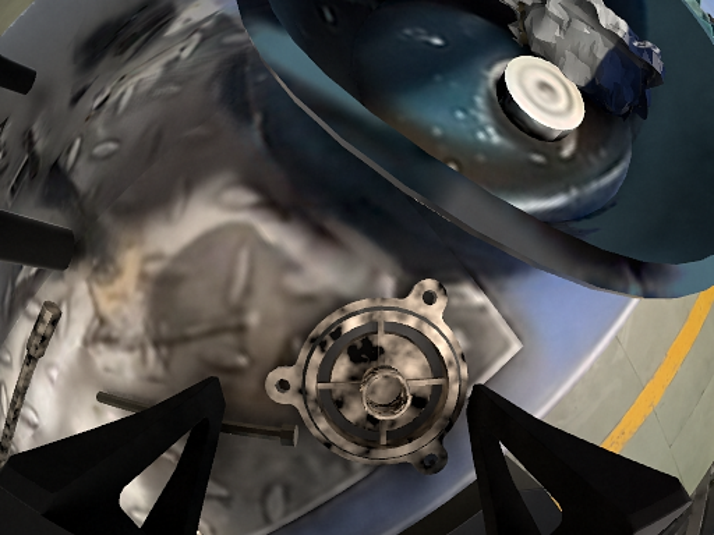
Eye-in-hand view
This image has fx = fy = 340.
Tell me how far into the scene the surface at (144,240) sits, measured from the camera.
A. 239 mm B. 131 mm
B

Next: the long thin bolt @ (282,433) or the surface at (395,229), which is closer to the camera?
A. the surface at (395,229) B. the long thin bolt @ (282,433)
B

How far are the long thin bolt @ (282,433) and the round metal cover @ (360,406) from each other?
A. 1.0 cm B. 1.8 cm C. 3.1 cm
C

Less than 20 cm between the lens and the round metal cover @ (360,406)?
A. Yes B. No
A

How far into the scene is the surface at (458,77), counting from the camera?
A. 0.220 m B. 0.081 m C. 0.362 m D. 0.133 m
D

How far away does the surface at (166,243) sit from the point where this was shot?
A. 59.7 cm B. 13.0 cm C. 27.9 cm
B

